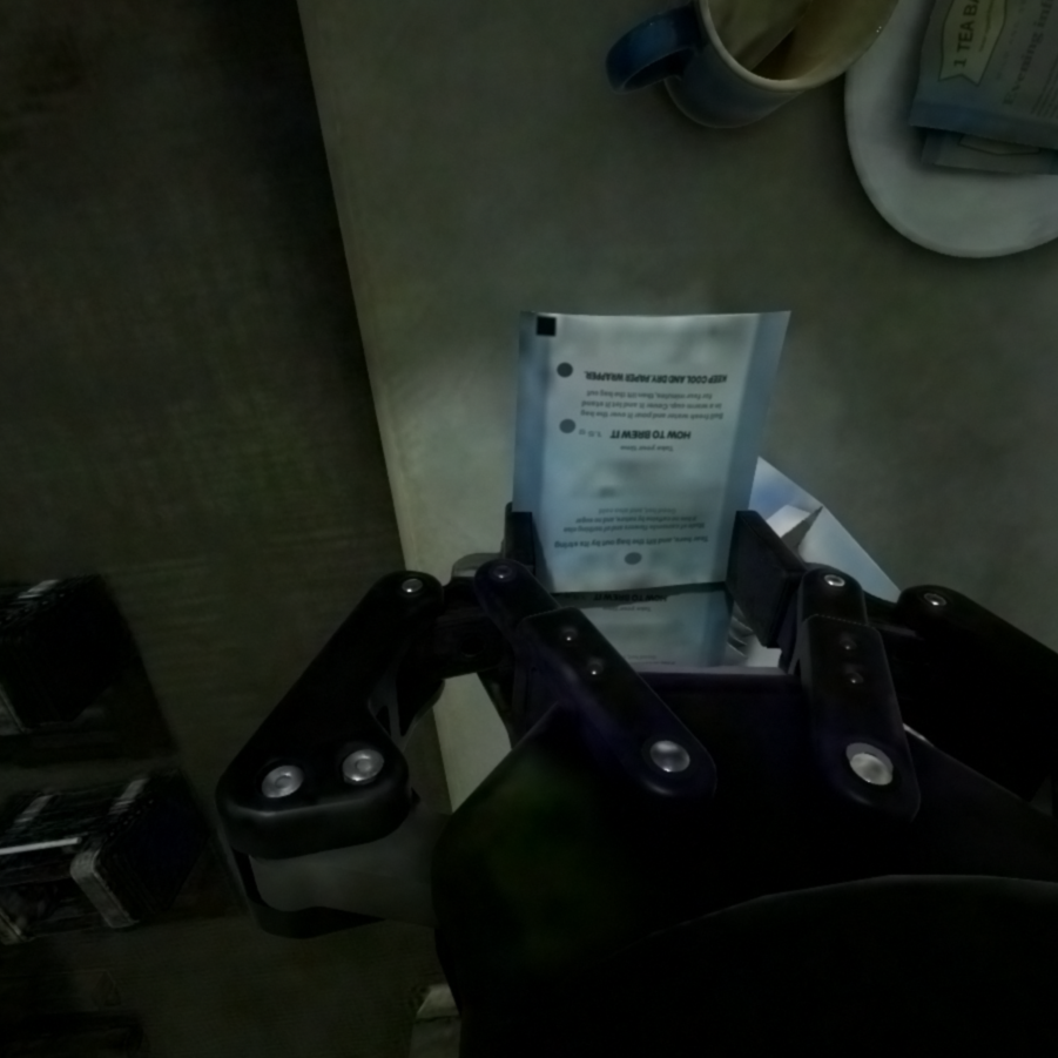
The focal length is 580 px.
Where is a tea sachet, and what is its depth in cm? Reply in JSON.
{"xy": [651, 423], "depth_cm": 14.9}
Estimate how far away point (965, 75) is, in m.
0.220
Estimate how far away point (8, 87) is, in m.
0.589
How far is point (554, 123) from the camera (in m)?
0.239
